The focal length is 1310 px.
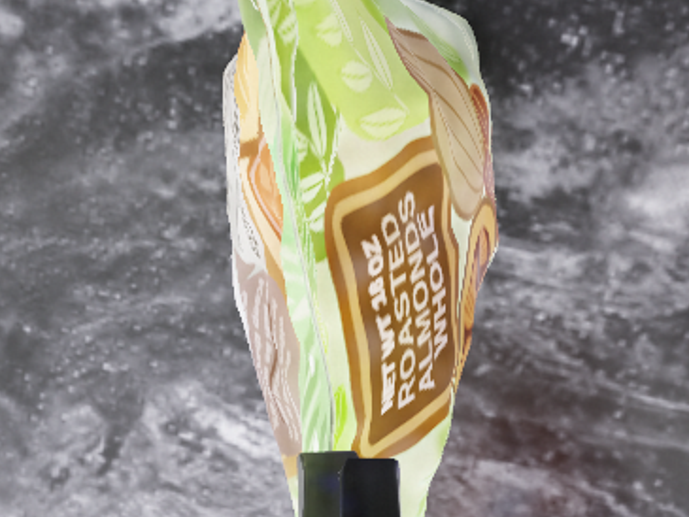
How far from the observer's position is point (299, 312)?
19.6cm

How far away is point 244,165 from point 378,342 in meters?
0.043

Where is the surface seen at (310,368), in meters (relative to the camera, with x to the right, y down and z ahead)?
(-0.005, 0.017, 0.200)

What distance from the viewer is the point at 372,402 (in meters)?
0.249

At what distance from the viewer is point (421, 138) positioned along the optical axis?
10.40 inches

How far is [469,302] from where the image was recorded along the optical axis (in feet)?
0.977

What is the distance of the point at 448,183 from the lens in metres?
0.274

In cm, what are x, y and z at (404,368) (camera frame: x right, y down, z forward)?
(1.2, 2.2, 26.0)

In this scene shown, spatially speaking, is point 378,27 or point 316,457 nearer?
point 316,457

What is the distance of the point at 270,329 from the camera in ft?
0.898

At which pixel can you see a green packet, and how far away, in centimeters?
(333, 191), 23.9 centimeters

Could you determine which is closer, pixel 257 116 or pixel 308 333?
pixel 308 333

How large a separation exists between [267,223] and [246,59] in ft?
0.129

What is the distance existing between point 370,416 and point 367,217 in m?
0.038

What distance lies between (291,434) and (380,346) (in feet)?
0.127

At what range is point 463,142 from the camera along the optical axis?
11.57 inches

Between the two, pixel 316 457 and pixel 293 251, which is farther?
pixel 293 251

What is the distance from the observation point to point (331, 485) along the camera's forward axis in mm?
164
